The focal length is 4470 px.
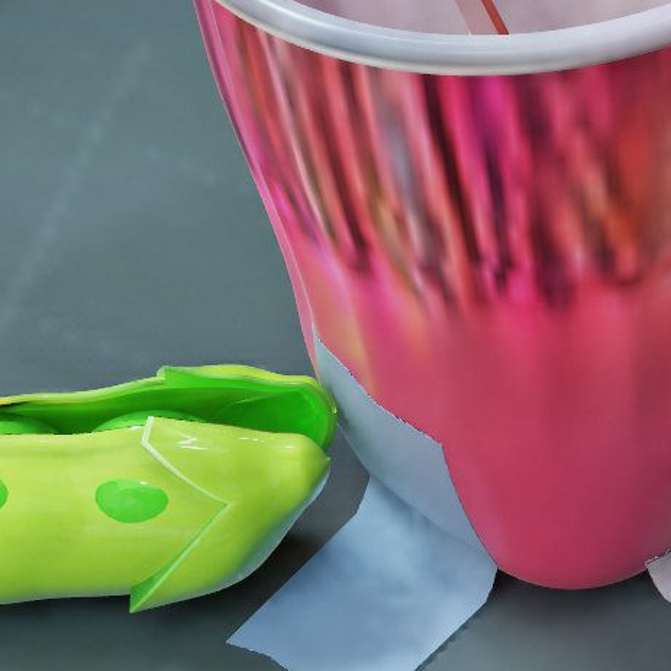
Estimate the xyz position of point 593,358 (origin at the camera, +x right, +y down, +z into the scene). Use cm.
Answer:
(3.3, 0.3, 56.7)

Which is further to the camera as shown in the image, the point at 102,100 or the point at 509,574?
the point at 102,100

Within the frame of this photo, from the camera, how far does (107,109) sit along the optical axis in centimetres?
69.4

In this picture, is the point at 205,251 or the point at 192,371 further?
the point at 205,251

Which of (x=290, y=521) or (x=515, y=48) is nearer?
(x=515, y=48)

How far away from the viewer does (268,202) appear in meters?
0.59

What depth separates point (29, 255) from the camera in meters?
0.67

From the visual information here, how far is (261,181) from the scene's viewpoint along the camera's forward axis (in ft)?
1.91

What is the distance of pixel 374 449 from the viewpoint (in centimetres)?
59.8

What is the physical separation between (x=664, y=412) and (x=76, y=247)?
12.5 centimetres

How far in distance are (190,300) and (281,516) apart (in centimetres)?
7.4

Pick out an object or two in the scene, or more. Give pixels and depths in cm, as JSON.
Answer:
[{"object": "green toy", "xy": [113, 507], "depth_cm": 59.3}]

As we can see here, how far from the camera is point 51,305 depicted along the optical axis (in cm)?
66.1

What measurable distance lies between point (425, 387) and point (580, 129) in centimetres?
5.7

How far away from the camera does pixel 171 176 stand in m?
0.68

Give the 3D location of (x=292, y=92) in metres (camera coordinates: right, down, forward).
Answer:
(-0.005, -0.030, 0.544)

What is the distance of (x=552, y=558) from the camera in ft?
1.96

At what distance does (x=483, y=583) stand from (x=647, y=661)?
0.085 ft
